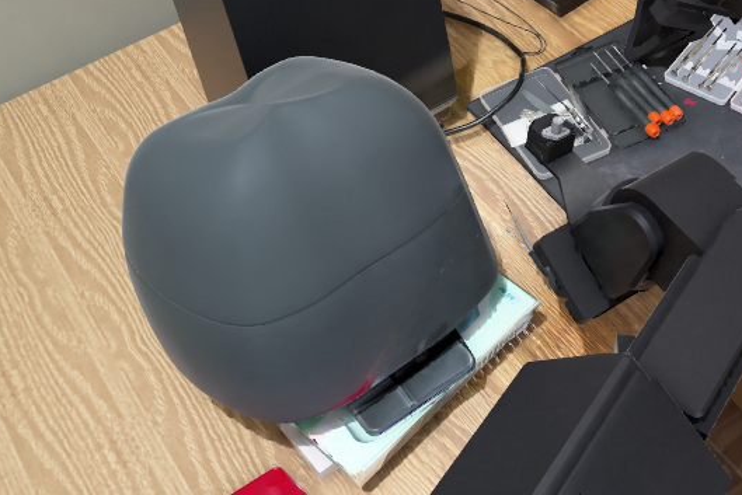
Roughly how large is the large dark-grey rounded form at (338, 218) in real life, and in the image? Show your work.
Real size ≈ 23.9 cm
Edge pixels: (148, 321), (455, 156)
Size in pixels = √((455 − 148)² + (321 − 156)²) = 349 px
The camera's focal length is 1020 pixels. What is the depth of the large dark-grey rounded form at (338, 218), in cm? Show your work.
Depth = focal length × real size ÷ size in pixels = 1020 × 23.9 ÷ 349 = 69.9 cm
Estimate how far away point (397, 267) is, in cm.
67.2
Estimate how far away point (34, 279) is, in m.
0.881
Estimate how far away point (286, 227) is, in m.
0.623
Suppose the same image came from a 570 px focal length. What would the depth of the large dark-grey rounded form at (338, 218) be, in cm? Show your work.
Depth = focal length × real size ÷ size in pixels = 570 × 23.9 ÷ 349 = 39.0 cm
